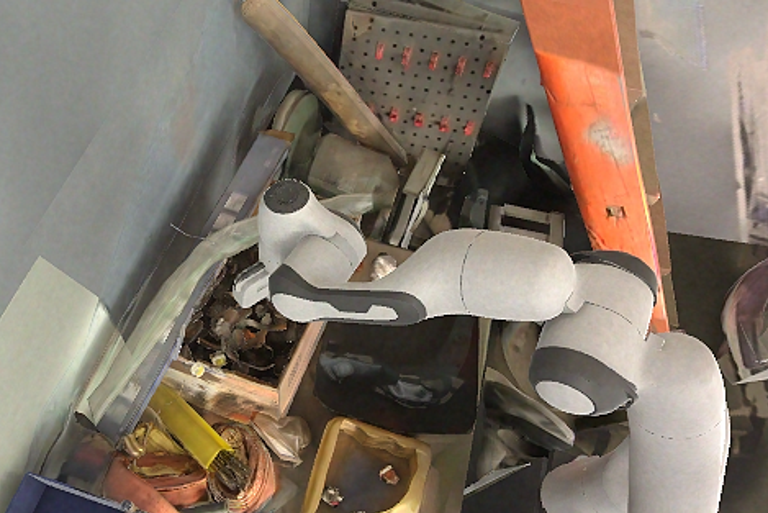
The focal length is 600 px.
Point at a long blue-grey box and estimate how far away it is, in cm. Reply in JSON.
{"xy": [159, 358], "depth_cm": 102.0}
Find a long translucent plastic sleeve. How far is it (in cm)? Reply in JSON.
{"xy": [246, 230], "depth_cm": 109.5}
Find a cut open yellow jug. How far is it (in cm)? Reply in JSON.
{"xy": [361, 444], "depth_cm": 122.6}
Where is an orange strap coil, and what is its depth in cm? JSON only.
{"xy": [261, 492], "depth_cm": 112.8}
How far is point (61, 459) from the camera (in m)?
0.93
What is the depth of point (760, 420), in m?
2.10
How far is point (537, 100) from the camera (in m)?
1.95
